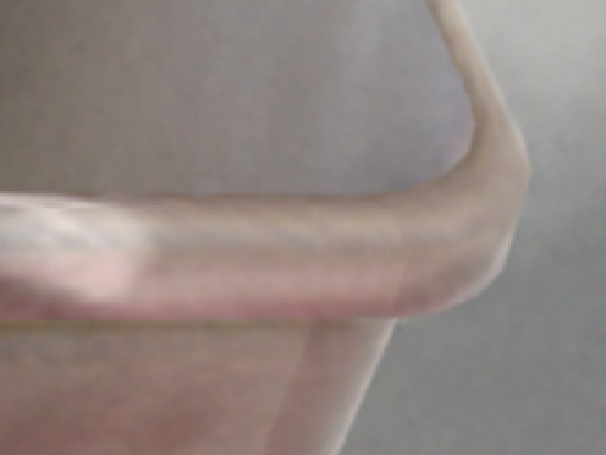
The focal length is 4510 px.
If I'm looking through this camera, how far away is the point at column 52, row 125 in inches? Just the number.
19.3
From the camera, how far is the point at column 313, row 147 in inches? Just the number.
16.6
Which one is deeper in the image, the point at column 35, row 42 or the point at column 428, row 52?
point at column 35, row 42
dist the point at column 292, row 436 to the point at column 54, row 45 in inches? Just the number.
4.1
